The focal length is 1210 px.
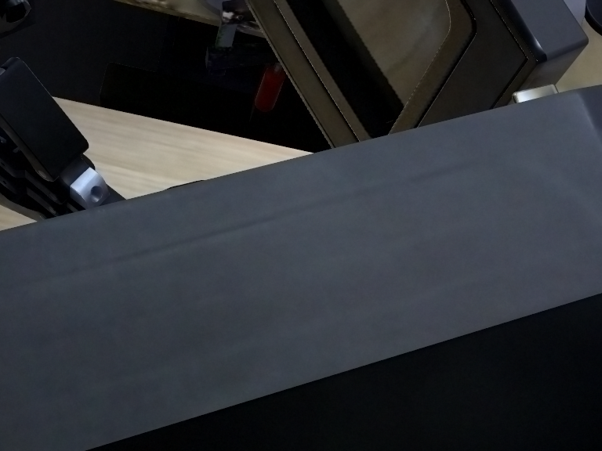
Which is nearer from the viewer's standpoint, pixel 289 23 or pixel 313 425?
pixel 313 425

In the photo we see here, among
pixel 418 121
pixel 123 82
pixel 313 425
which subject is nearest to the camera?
pixel 313 425

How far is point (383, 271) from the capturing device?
0.520m

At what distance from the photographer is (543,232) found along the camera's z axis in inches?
21.37

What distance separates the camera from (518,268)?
0.533m

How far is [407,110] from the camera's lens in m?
0.708

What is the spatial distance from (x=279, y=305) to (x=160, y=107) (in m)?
1.440

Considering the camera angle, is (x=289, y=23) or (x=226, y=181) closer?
(x=226, y=181)

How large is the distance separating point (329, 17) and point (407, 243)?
0.297 meters

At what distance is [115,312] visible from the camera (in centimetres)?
49.0

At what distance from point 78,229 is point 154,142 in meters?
0.653

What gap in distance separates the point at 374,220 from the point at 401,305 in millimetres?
40

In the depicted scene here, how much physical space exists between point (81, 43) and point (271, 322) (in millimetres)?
1640

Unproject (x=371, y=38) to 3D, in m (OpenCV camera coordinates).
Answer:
(0.044, -0.116, 0.748)

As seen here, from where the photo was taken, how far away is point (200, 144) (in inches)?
45.50

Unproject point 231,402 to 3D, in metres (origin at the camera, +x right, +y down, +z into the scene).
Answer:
(-0.028, 0.071, 0.485)

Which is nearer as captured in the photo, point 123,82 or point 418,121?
point 418,121

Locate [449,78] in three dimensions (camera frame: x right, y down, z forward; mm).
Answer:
(80, -79, 652)

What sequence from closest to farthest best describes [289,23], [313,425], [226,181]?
1. [313,425]
2. [226,181]
3. [289,23]

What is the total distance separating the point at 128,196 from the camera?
44.12 inches

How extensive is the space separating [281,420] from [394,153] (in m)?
0.134

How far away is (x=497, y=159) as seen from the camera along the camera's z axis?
0.553 meters

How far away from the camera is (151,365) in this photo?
0.484m
